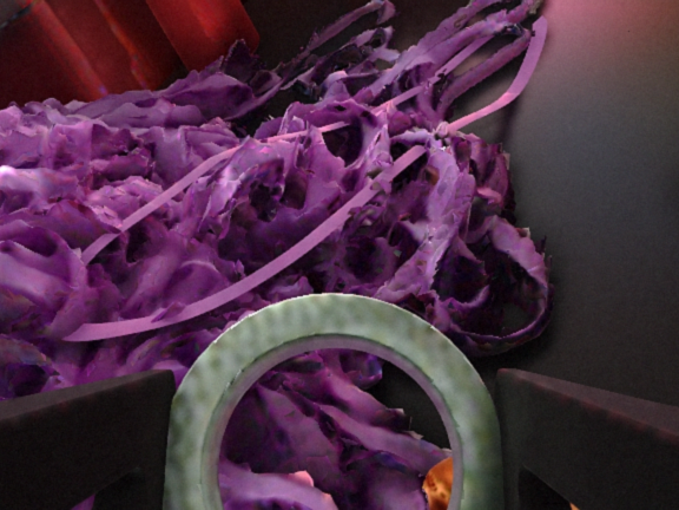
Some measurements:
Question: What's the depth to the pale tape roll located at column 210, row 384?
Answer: Roughly 89 millimeters

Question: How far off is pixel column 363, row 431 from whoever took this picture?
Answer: Roughly 223 millimeters

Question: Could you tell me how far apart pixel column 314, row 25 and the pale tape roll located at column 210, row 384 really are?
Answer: Roughly 487 millimeters

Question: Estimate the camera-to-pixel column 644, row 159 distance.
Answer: Roughly 282 millimeters

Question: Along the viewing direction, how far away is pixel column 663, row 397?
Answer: Roughly 207 millimeters

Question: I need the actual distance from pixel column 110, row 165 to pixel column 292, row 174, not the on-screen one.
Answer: Roughly 104 millimeters

